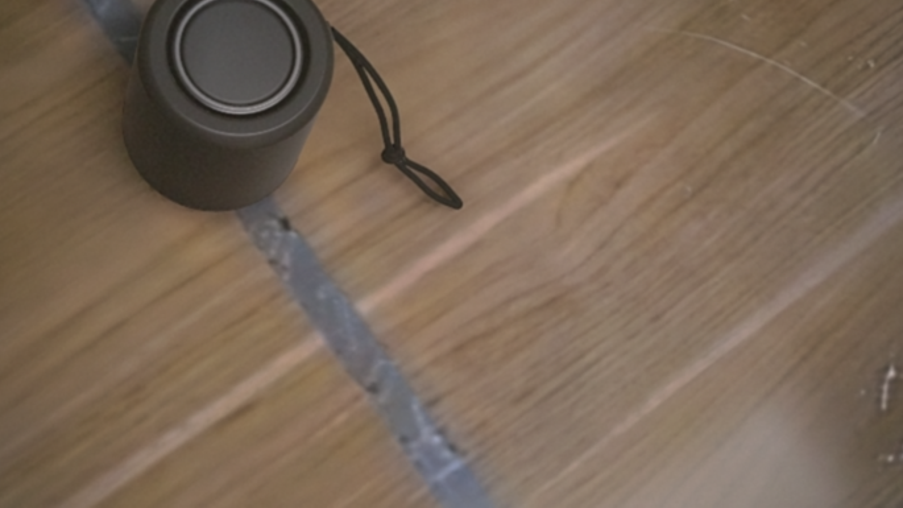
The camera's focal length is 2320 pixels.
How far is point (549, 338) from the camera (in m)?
1.025
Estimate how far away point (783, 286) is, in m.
1.054
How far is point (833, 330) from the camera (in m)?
1.053
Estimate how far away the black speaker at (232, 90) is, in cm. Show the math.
Physical size ≈ 7.7 cm
Opposite edges: (137, 47), (312, 127)
Apparent size = √((312 - 137)² + (127 - 47)²) = 192 px
Distance = focal length · physical size / apparent size = 2320 · 7.7 / 192 = 93.0 cm
